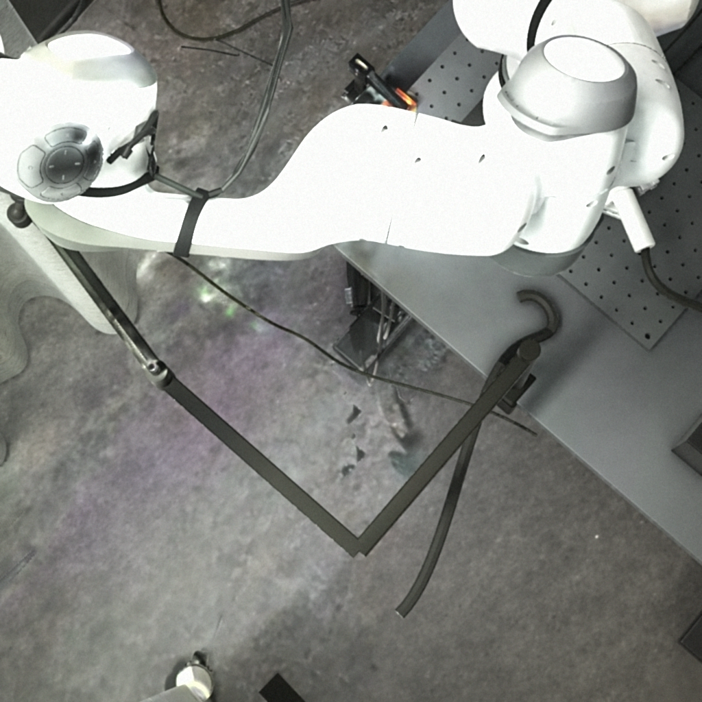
closer to viewer the spot at pixel column 37, row 371 vs the spot at pixel column 514, row 47:
the spot at pixel column 514, row 47
depth to the spot at pixel column 31, row 363:
2.73 m
the spot at pixel column 371, row 135 camera distance:
1.12 m
the spot at pixel column 473, row 99 depth value:
1.85 m
